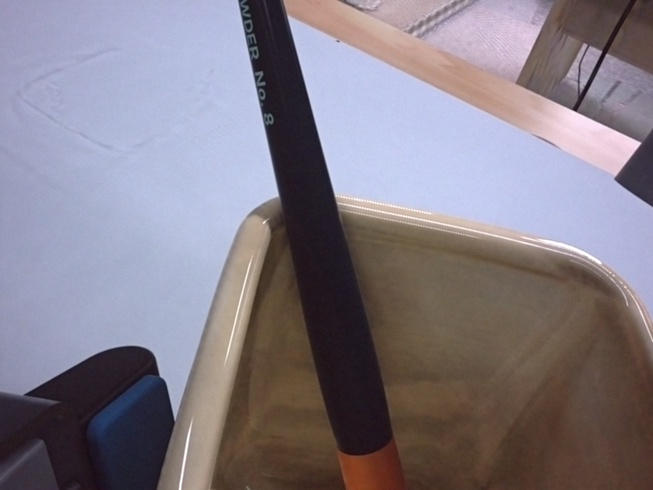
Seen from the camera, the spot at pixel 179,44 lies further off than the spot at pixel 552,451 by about 9.6 in.
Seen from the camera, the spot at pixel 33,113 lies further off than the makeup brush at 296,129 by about 7.9 in.
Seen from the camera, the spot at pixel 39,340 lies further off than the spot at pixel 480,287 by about 3.4 in.
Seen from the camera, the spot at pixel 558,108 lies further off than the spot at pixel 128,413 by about 14.7 in.
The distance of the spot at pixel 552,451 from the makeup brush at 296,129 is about 3.6 in.
